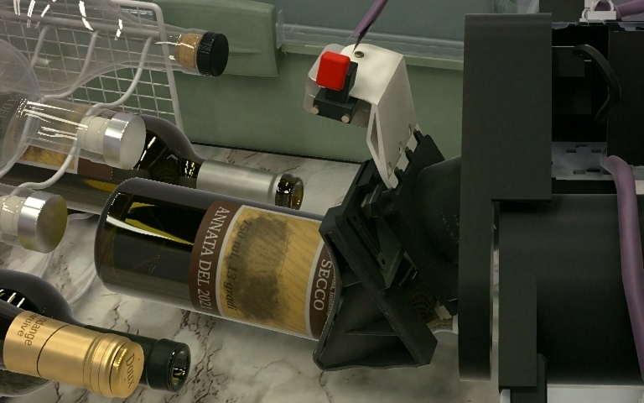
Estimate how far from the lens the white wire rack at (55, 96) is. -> 963 mm.
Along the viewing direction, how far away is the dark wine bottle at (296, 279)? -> 838 mm.
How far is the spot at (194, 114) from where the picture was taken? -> 1086 mm.
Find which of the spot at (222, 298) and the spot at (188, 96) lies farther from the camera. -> The spot at (188, 96).
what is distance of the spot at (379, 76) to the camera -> 787 mm.
